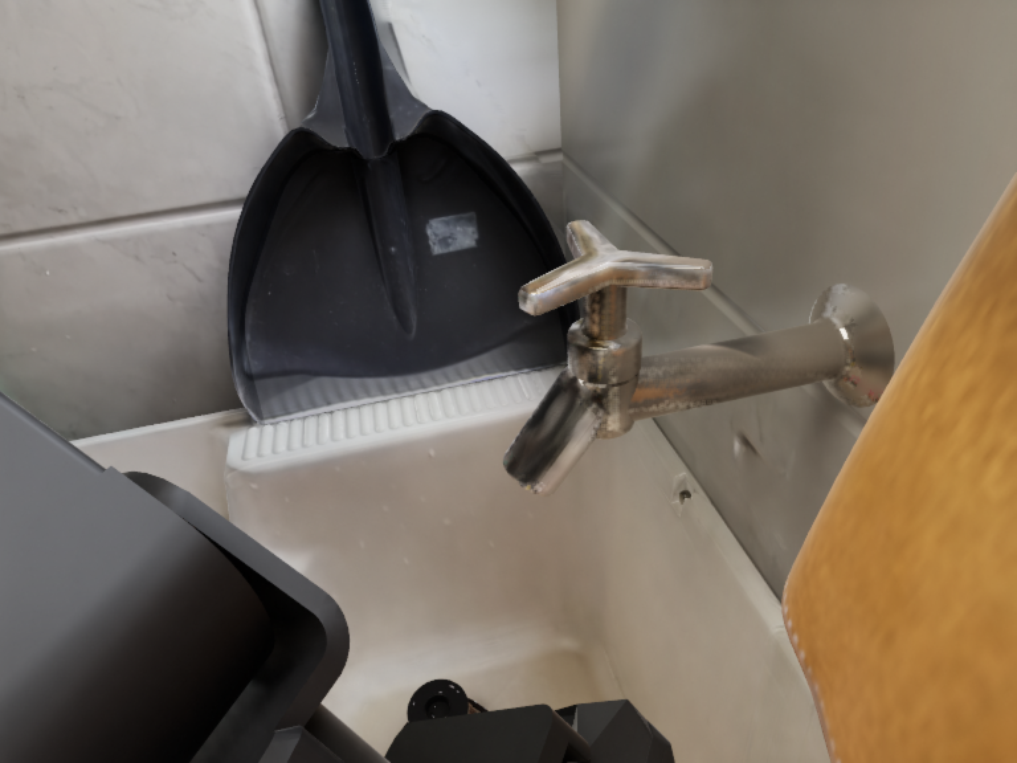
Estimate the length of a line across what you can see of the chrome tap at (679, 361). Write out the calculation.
Physical size ≈ 11.6 cm
Edge pixels: (540, 401), (877, 306)
Size in pixels = sqrt((877 - 540)^2 + (401 - 306)^2) = 350 px
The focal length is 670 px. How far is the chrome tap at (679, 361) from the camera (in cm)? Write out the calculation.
Distance from the camera = focal length * physical size / size in pixels = 670 * 11.6 / 350 = 22.2 cm
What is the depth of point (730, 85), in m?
0.28
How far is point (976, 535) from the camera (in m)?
0.10
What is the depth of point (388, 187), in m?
0.47
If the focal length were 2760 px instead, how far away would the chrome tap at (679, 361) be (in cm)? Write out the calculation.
Distance from the camera = focal length * physical size / size in pixels = 2760 * 11.6 / 350 = 91.5 cm
